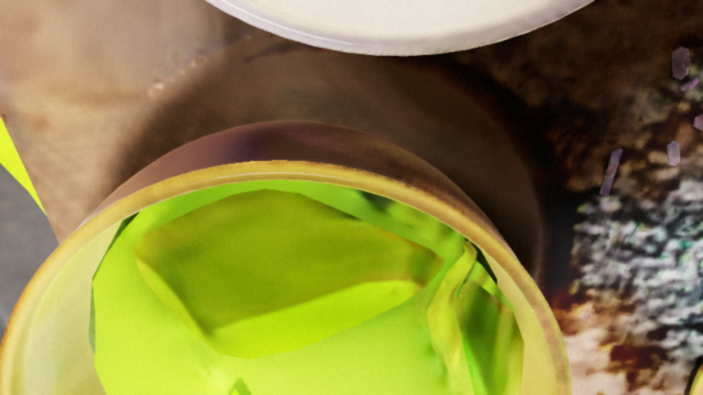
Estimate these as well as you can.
### In this picture, how far from the camera is the lettuce leaf at <282, 273> in inches? Format: JSON
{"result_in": 6.1}

### In this picture, how far from the camera is the spot at pixel <473, 360> in inches? Format: JSON
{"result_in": 6.5}

### In this picture, how far from the camera is the spot at pixel <335, 269> in inches? Format: JSON
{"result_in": 6.1}

### In this picture, how far from the camera is the spot at pixel <661, 10> in inches? Format: JSON
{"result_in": 7.1}

